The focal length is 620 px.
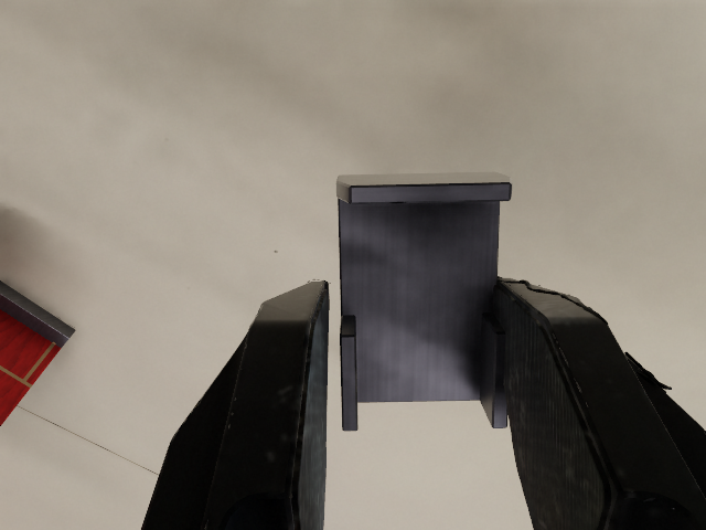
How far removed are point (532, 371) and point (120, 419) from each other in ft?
0.98

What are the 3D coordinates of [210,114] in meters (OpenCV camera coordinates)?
(-0.049, -0.051, 0.211)

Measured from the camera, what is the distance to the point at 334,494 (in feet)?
1.11

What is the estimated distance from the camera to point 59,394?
12.93 inches

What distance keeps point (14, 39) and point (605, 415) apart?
22.0 cm

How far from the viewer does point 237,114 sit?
209 mm

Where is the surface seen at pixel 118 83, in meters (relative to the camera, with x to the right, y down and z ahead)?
(-0.079, -0.061, 0.210)

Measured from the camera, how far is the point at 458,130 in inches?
7.80

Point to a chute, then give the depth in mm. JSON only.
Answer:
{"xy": [449, 248], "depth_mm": 101}

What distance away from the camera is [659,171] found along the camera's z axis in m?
0.19

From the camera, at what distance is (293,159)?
0.22 metres

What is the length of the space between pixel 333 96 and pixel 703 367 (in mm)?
173

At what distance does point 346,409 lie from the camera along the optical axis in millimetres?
97

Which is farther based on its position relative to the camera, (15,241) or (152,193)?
(15,241)

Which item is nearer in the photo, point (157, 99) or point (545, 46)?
point (545, 46)

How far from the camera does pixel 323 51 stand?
19.1 cm

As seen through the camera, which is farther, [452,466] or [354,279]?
[452,466]

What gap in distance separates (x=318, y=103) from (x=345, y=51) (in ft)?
0.06
